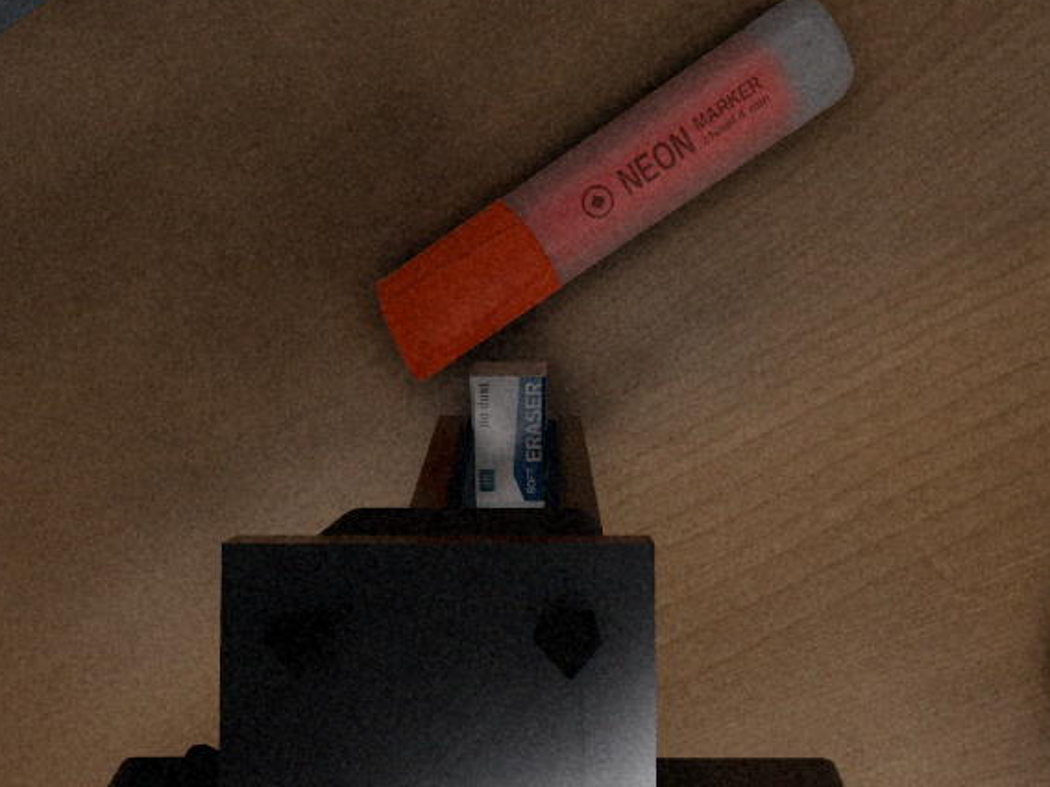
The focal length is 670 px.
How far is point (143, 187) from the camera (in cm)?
15.6
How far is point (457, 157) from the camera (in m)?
0.155
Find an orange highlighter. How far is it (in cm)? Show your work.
Pixel: (721, 93)
Opposite edges: (538, 240), (838, 31)
Span in the image = sqrt((838 - 538)^2 + (240 - 31)^2) = 366 px
Real span ≈ 7.4 cm
Depth = focal length * real span / span in the image = 670 * 7.4 / 366 = 13.5 cm
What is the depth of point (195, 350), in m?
0.167
